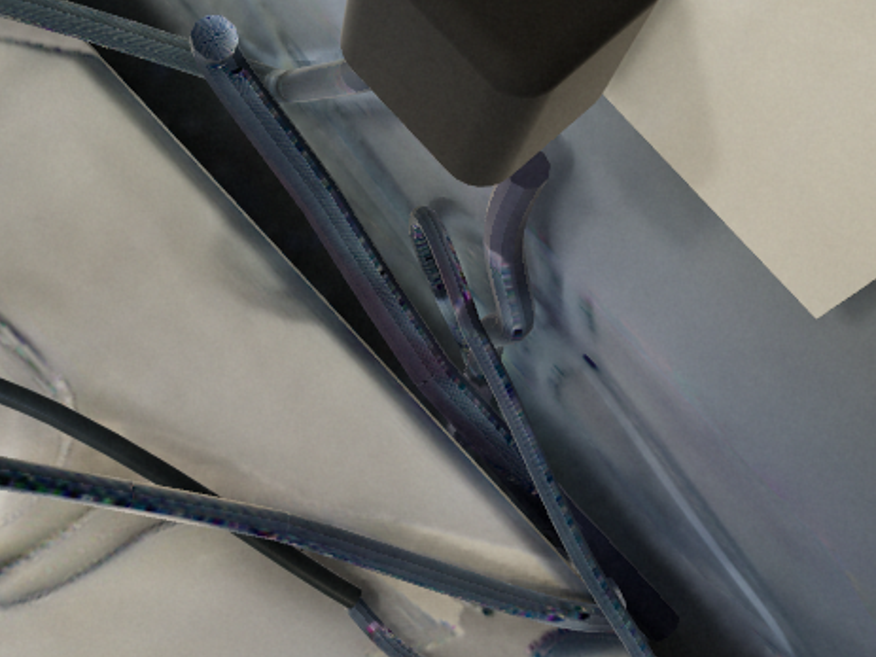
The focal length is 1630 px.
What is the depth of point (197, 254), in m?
0.37
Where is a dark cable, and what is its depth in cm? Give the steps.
Pixel: (398, 332)
Edges: (198, 20), (554, 541)
Apparent span = √((554 − 198)² + (541 − 20)²) = 631 px
Actual span ≈ 14.4 cm
Distance from the camera = focal length × actual span / apparent span = 1630 × 14.4 / 631 = 37.2 cm
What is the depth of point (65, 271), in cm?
36.2
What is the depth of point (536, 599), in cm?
34.7
